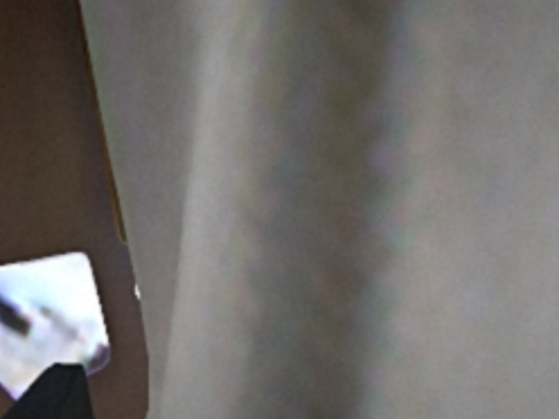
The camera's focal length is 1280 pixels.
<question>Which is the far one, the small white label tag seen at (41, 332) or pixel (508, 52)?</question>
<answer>small white label tag seen at (41, 332)</answer>
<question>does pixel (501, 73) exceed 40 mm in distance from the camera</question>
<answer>yes</answer>
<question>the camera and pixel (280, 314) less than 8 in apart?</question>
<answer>yes</answer>
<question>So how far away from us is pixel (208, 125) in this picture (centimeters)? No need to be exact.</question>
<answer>10</answer>
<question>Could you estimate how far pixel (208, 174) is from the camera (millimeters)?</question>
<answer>99</answer>
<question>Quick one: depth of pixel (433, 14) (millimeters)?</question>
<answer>88</answer>
